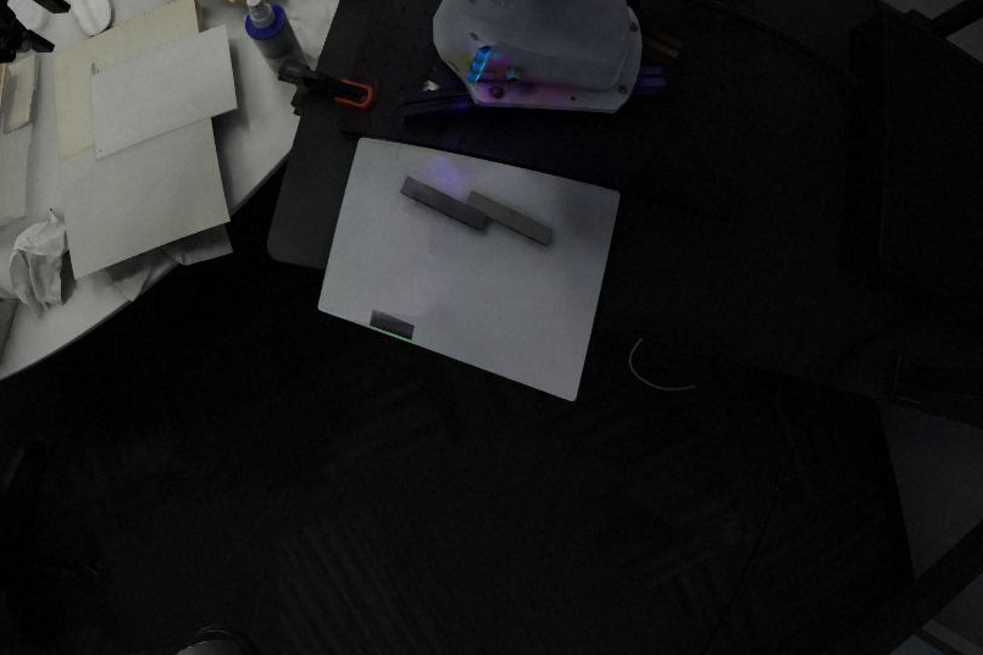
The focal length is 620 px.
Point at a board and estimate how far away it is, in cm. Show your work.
Pixel: (417, 240)
Endpoints: (334, 234), (598, 296)
Size in the image = sqrt((598 - 334)^2 + (296 - 234)^2) = 271 px
Real size: about 28.7 cm
Distance from the camera = focal length * real size / size in the image = 620 * 28.7 / 271 = 65.7 cm
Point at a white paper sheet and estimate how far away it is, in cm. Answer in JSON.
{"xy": [198, 77], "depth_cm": 68.4}
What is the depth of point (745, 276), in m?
0.666
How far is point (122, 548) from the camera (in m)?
1.466
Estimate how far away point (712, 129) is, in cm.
63.9
